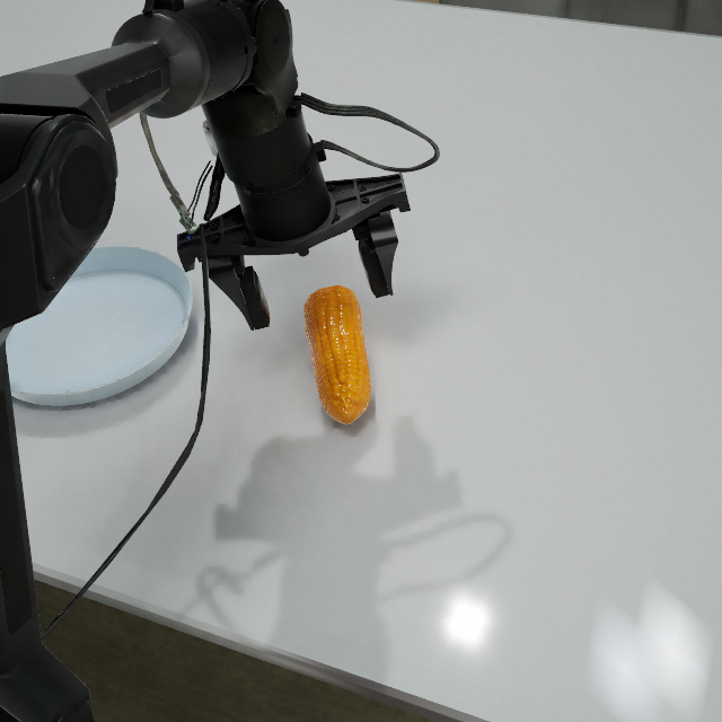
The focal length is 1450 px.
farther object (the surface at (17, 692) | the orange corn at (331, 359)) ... the orange corn at (331, 359)
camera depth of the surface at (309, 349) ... 1068 mm
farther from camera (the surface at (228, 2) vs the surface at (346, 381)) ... the surface at (346, 381)
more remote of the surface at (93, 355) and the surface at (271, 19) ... the surface at (93, 355)
